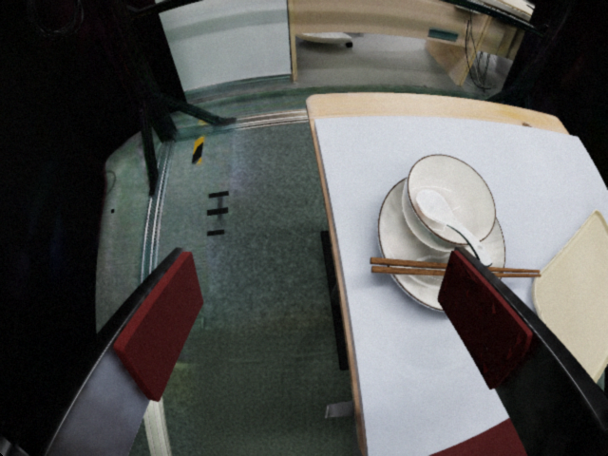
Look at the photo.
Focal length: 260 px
> What's the z-distance of the white soup spoon at x=442, y=212 from the camera? [mm] Say it as you would aloud.
two hundred ninety-three millimetres
> Check whether the distance from the camera to pixel x=313, y=270 is below 400 millimetres.
nope
> Is it the case that the brown wooden chopstick at x=408, y=271 is closer to the camera than pixel x=235, y=441?
yep
